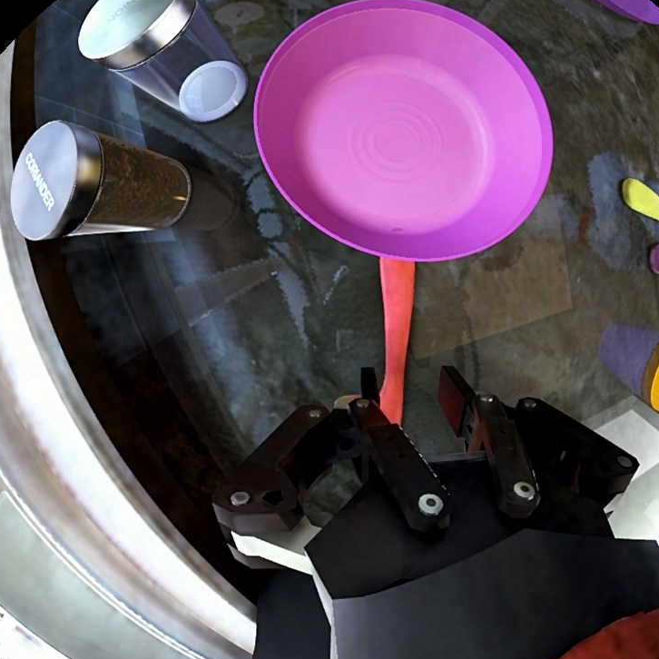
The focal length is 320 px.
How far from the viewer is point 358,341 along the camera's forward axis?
7.16 inches

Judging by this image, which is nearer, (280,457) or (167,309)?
(280,457)

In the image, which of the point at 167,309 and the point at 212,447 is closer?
the point at 167,309

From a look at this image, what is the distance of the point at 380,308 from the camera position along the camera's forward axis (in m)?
0.176

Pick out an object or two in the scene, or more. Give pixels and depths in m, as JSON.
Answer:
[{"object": "lime green utensil", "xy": [644, 202], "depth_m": 0.138}, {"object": "spice jar", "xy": [160, 193], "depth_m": 0.128}, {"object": "pink bowl", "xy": [340, 107], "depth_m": 0.137}]

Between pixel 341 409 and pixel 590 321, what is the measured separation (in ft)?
0.608

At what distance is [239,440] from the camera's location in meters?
0.204

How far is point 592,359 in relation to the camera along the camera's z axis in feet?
0.586

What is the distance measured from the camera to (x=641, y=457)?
8.10 inches

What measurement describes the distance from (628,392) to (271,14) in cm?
38.2

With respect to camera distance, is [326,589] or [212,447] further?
[212,447]

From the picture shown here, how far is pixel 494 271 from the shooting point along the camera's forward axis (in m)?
0.167

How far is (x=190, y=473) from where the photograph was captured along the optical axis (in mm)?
215

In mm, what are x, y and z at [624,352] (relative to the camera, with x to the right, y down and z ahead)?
(231, 12, 176)

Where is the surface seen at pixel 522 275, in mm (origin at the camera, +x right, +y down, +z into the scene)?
(114, -35, 166)

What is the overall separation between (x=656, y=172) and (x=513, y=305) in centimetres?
18.3

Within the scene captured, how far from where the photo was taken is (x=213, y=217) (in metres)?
0.164

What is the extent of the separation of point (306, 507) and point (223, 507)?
17.7cm
